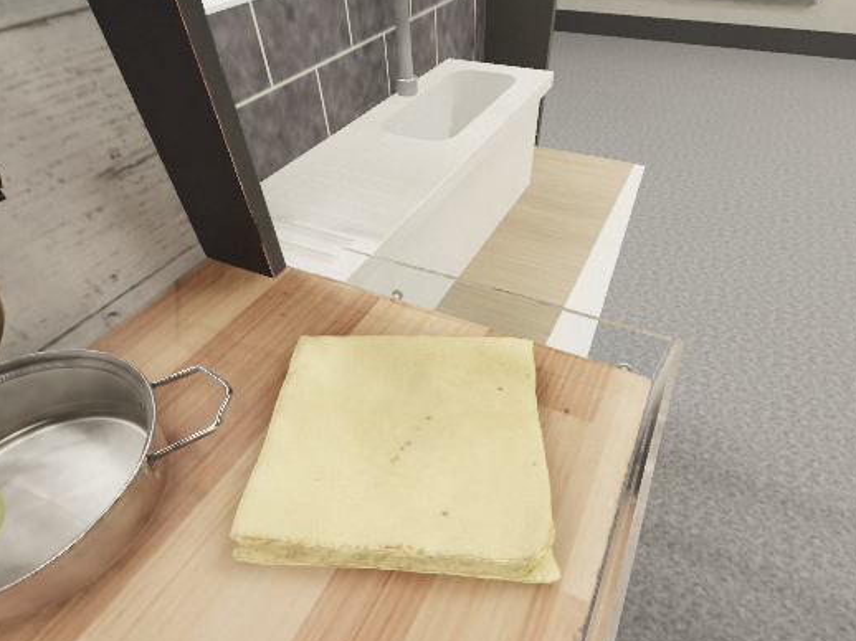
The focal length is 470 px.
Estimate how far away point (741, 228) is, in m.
1.353
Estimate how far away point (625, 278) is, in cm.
121.6
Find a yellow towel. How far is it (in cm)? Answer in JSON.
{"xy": [390, 420], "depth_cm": 18.3}
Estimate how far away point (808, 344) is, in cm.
104.7
